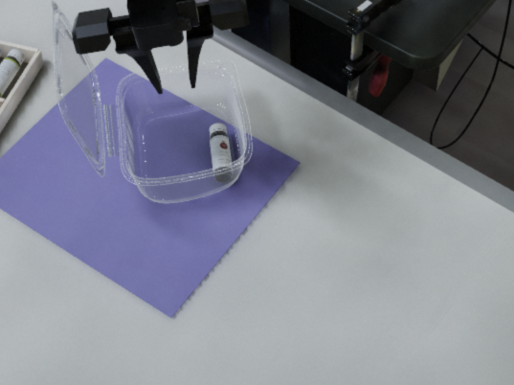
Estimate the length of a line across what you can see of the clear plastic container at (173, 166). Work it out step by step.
True size ~ 17.3 cm
Opposite edges: (107, 143), (249, 124)
Apparent size = sqrt((249 - 107)**2 + (143 - 124)**2) = 143 px
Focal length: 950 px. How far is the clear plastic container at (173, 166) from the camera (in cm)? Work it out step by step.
Distance = focal length * true size / apparent size = 950 * 17.3 / 143 = 114.9 cm
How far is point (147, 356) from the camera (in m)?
1.046
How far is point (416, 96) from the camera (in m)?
2.206
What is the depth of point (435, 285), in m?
1.095
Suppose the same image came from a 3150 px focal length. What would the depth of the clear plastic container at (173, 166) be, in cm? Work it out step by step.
Distance = focal length * true size / apparent size = 3150 * 17.3 / 143 = 381.1 cm
